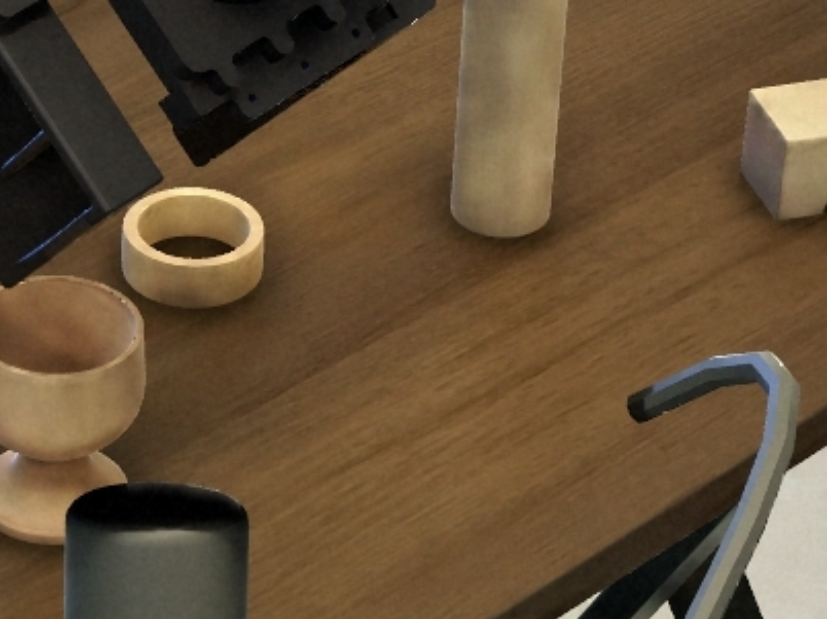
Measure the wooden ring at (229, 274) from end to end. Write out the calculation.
Actual span ≈ 4.0 cm
Opposite edges: (121, 247), (262, 247)
Span in the image = 262 - 121 = 141 px
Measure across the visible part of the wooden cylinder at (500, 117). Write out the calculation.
Actual span ≈ 2.9 cm
Opposite edges: (456, 114), (557, 121)
Span in the image = √((557 - 456)² + (121 - 114)²) = 101 px
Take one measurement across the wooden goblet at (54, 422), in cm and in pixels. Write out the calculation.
Actual span ≈ 7.1 cm
Opposite edges: (54, 275), (54, 544)
Span in the image = 544 - 275 = 269 px
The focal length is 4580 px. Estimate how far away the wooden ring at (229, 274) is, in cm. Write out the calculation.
Depth = focal length × actual span / span in the image = 4580 × 4.0 / 141 = 129.9 cm
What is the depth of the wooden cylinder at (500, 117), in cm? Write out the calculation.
Depth = focal length × actual span / span in the image = 4580 × 2.9 / 101 = 131.5 cm
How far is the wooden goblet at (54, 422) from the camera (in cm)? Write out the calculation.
Depth = focal length × actual span / span in the image = 4580 × 7.1 / 269 = 120.9 cm
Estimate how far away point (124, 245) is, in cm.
131.0
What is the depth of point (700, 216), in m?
1.356
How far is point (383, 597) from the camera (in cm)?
120.5
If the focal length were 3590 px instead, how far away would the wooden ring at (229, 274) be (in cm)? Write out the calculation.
Depth = focal length × actual span / span in the image = 3590 × 4.0 / 141 = 101.8 cm
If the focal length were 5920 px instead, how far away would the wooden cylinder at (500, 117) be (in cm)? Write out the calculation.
Depth = focal length × actual span / span in the image = 5920 × 2.9 / 101 = 170.0 cm
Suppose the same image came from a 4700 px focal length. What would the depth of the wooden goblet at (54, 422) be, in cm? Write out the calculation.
Depth = focal length × actual span / span in the image = 4700 × 7.1 / 269 = 124.1 cm
